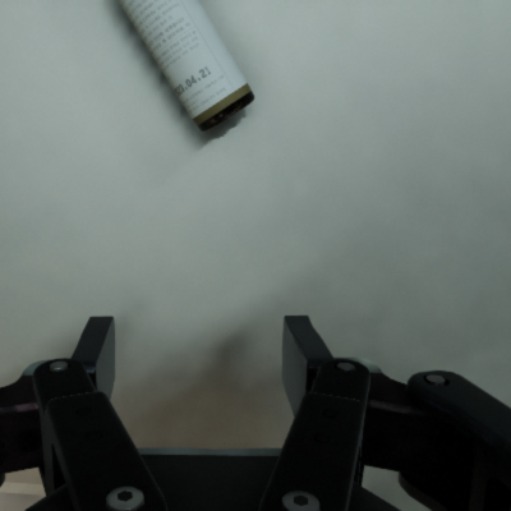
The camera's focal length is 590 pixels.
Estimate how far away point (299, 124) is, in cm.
23.2
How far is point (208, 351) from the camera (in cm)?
25.3
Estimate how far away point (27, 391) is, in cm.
13.7
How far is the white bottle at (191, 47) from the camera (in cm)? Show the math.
Actual span: about 2.3 cm
Edges: (160, 67), (217, 32)
Apparent span = sqrt((217 - 160)^2 + (67 - 32)^2) = 67 px
Distance = focal length * actual span / apparent span = 590 * 2.3 / 67 = 20.3 cm
